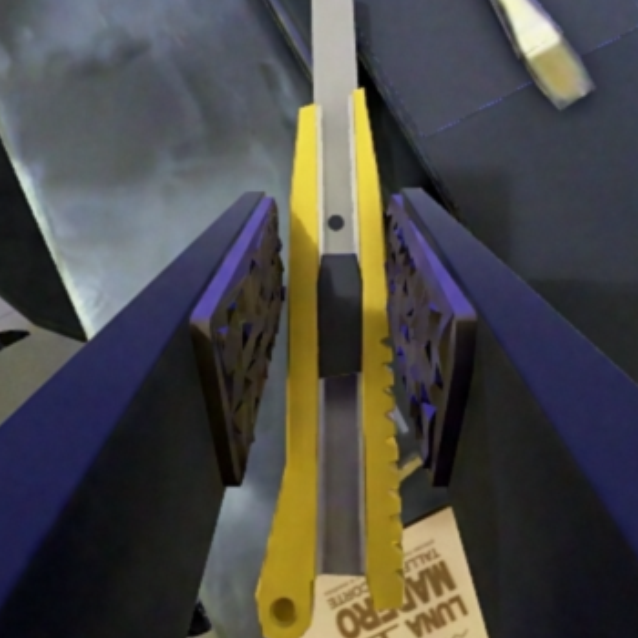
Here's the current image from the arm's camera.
Q1. What's the 3D distance the paintbrush near (529, 46) to the yellow utility knife near (356, 400)? Roughly is fine. Tell me briefly.
A1. 11 centimeters or so.

Q2. Depth reading at the paintbrush near (529, 46)? Roughly is fine. Tell me briefly.
A2. Roughly 10 centimeters from the viewpoint.

Q3. need distance point (104, 544) to point (418, 150)
Roughly is fine. Tell me briefly.
A3. Somewhere around 12 centimeters.

Q4. How far is the yellow utility knife near (356, 400) from me, looking through this camera? Roughly is fine. Tell me briefly.
A4. 8 centimeters, roughly.

Q5. What is the distance between point (137, 314) and point (257, 327), measured point to point? Roughly is fine. Tell me briefly.
A5. 2 centimeters

